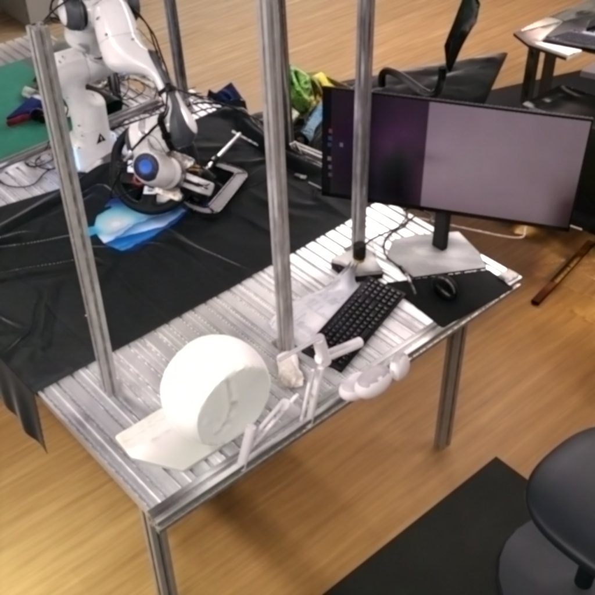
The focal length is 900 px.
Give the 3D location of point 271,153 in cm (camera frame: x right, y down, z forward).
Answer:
(-5.5, -30.1, 186.9)

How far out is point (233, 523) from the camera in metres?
2.690

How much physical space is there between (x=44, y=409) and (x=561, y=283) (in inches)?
79.49

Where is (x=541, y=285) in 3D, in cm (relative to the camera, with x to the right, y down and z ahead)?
(96.5, -4.9, 353.9)

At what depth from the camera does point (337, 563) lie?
101.62 inches

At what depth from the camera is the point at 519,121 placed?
2168 millimetres

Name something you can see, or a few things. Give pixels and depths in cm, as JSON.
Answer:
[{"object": "screen", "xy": [416, 132], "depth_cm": 226.8}, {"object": "black computer mouse", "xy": [444, 283], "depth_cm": 235.3}]

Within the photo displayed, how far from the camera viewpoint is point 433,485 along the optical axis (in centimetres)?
279.1

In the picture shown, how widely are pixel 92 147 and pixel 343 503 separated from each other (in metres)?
1.346

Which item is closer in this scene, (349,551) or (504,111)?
(504,111)

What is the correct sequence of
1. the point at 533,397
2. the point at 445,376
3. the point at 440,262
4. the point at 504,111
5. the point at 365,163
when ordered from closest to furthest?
the point at 504,111 < the point at 365,163 < the point at 440,262 < the point at 445,376 < the point at 533,397

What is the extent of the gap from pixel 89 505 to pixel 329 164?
1279mm

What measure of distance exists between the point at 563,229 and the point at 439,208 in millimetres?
323

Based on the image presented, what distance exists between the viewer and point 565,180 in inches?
87.79

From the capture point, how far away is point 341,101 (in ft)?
7.464

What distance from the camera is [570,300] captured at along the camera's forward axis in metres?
3.463

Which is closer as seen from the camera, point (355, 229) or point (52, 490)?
point (355, 229)

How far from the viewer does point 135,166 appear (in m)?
2.239
